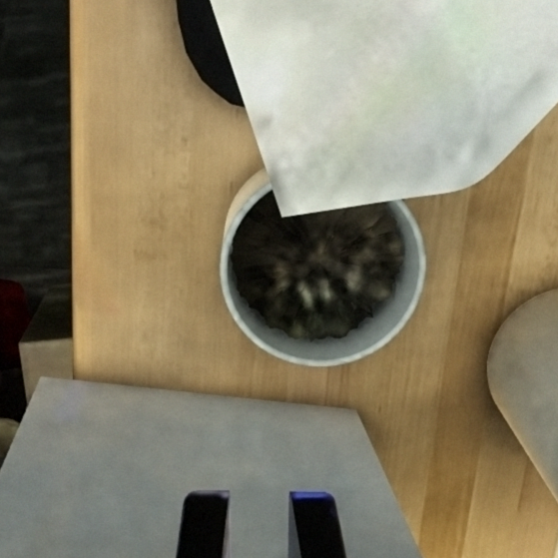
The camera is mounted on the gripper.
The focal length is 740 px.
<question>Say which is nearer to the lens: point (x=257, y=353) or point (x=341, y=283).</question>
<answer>point (x=341, y=283)</answer>
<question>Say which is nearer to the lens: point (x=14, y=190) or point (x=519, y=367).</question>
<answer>point (x=519, y=367)</answer>
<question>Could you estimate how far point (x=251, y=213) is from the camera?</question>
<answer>~303 millimetres</answer>
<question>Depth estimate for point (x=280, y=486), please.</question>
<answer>~301 millimetres</answer>
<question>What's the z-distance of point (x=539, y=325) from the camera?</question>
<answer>~338 millimetres</answer>
